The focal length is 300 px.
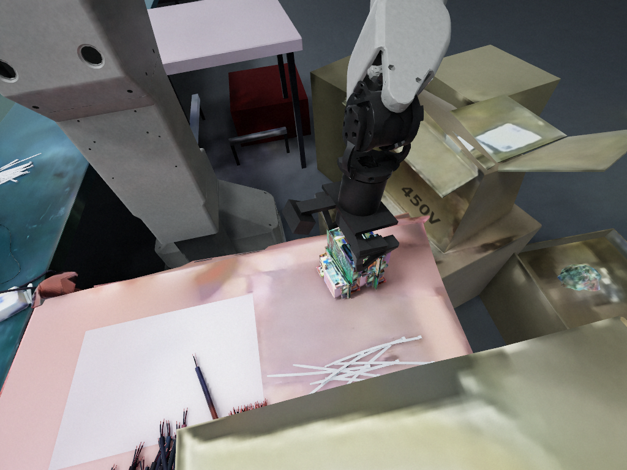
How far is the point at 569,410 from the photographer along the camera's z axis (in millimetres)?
165

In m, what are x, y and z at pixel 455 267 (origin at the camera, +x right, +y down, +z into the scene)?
(0.424, 0.096, 0.891)

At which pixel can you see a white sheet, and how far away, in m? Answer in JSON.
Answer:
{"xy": [142, 378], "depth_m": 0.467}

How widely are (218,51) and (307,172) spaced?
2.780 ft

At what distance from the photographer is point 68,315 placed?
1.794 ft

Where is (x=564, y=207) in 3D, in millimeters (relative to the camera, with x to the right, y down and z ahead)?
(1313, -143, 1568)

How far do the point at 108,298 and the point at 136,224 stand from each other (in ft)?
4.323

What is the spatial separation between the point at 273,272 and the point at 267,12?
1390 millimetres

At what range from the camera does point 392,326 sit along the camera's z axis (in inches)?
19.34

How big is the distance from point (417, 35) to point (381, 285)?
14.89 inches

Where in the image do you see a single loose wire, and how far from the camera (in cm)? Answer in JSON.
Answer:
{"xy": [207, 393], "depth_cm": 43.7}

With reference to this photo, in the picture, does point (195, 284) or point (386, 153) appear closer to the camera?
point (386, 153)

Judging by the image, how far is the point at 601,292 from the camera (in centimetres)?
98.1

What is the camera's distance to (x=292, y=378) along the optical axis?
452mm

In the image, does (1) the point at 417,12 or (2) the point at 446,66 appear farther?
(2) the point at 446,66

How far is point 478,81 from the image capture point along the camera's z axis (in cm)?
108.6

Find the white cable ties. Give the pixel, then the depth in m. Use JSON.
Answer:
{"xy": [351, 373], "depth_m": 0.448}

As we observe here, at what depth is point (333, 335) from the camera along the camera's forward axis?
48.9cm

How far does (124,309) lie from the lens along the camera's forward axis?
1.791 feet
